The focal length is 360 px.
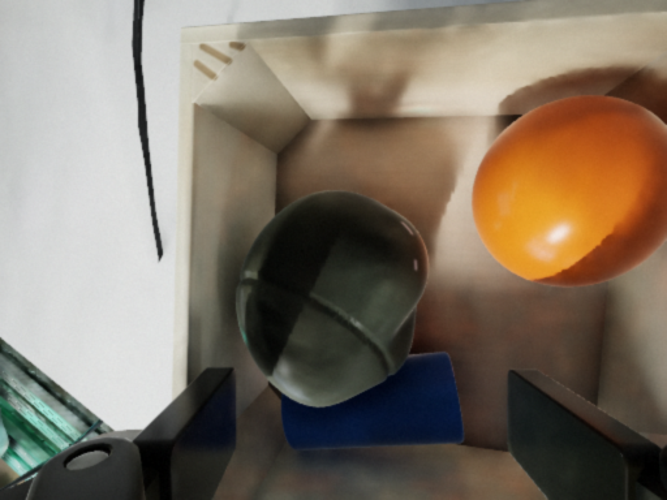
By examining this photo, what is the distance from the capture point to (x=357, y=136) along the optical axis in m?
0.140

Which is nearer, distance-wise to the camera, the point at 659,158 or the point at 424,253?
the point at 659,158

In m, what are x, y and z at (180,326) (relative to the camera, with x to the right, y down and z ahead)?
(-0.039, 0.020, 0.093)

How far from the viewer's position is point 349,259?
0.320 feet

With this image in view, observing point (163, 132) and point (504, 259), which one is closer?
point (504, 259)

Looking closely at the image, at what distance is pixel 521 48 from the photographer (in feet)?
0.276

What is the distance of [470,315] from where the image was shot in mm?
135

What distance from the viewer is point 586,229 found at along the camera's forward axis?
82mm

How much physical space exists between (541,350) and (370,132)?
4.01 inches

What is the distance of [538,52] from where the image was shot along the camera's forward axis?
0.086 m

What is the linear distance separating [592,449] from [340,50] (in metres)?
0.097

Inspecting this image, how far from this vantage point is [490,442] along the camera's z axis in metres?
0.135

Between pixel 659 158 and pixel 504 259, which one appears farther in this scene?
pixel 504 259

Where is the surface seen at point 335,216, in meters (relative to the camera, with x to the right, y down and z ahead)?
(0.001, -0.010, 0.104)

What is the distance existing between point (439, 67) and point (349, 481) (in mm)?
125

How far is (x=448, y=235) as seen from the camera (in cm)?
13.5

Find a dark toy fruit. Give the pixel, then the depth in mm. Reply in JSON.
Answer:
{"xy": [332, 311], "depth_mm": 98}

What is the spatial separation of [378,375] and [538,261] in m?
0.053

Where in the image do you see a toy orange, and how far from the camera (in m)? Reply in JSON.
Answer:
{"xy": [603, 158], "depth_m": 0.079}
